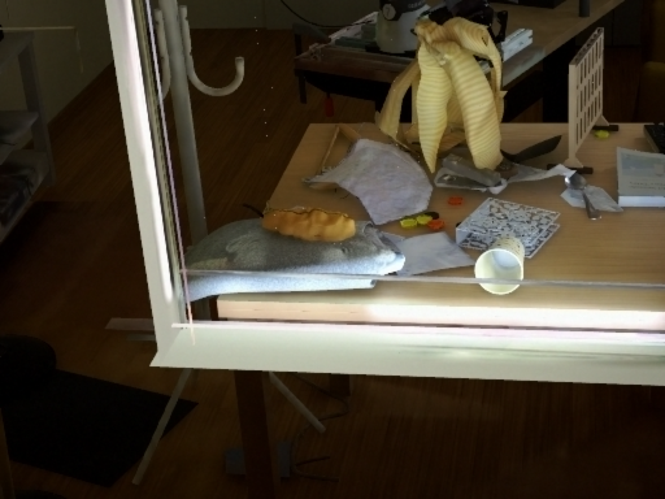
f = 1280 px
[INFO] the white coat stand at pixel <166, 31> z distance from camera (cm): 275
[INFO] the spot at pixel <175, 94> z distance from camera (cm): 281
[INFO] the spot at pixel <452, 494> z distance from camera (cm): 297
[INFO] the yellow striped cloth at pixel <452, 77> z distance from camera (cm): 257
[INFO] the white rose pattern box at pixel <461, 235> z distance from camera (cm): 247
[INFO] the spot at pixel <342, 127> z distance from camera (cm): 304
